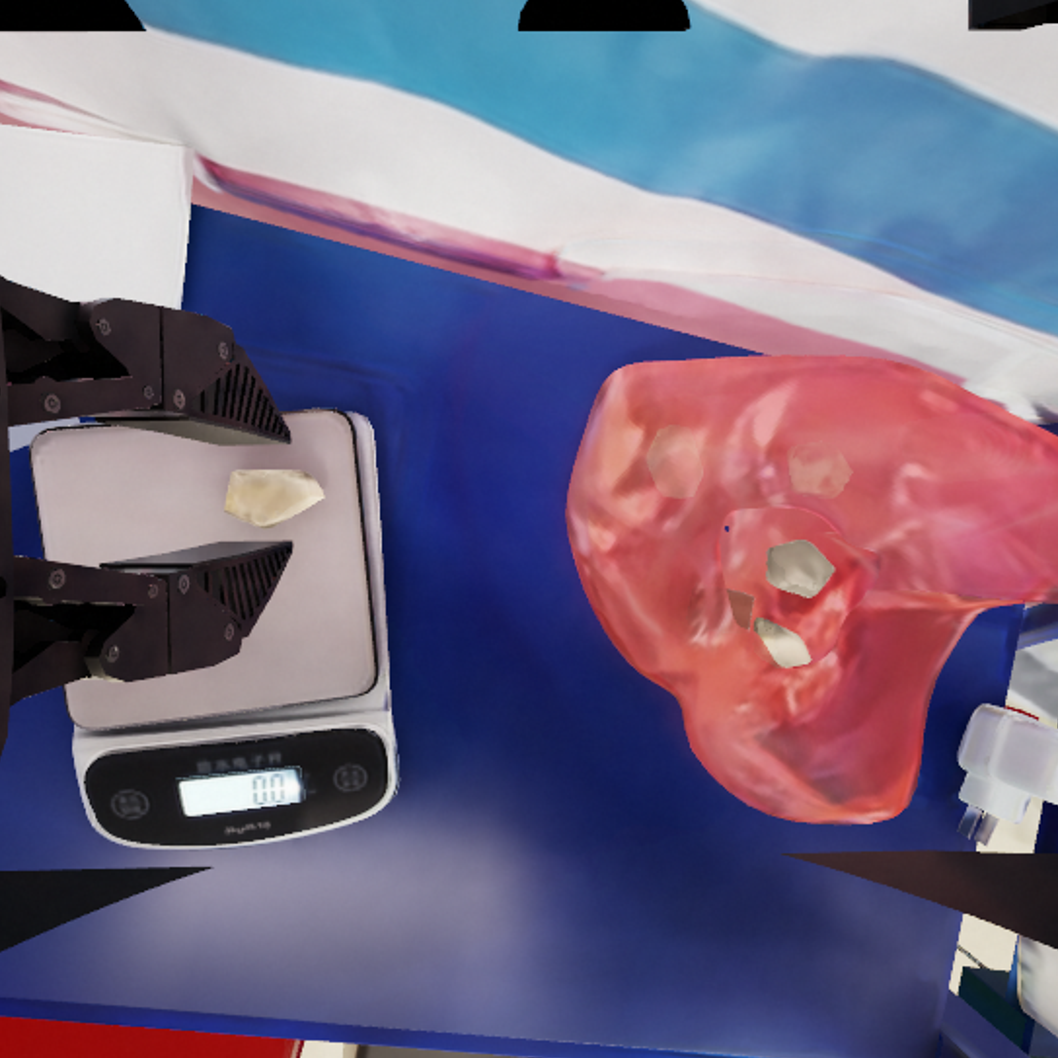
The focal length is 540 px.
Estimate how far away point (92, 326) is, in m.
0.103
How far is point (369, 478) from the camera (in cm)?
24.6
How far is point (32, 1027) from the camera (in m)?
0.487
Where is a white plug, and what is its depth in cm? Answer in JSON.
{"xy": [1033, 764], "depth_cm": 28.4}
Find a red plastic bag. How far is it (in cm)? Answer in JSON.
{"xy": [866, 462], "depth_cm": 24.7}
